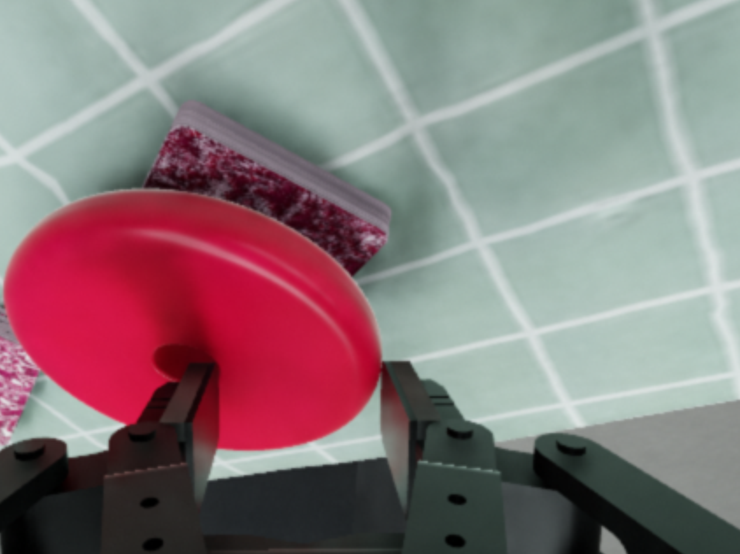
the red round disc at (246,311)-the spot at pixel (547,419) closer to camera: red round disc at (246,311)
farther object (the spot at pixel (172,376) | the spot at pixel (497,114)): spot at pixel (172,376)
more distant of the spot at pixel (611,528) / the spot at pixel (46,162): spot at pixel (46,162)
